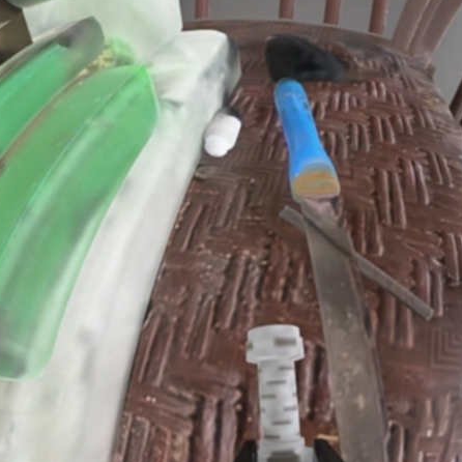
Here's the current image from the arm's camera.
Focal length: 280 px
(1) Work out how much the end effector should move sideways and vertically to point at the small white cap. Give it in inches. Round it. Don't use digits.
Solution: left one inch; up five inches
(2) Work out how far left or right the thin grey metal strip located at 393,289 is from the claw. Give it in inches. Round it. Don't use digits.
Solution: right two inches
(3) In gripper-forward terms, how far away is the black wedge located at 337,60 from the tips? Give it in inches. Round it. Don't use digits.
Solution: seven inches
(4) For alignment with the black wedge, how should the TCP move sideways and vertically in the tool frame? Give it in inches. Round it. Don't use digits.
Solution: right two inches; up eight inches
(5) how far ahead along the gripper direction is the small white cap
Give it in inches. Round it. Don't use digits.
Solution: four inches
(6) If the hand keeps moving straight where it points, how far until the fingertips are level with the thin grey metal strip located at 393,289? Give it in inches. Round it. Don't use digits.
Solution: two inches
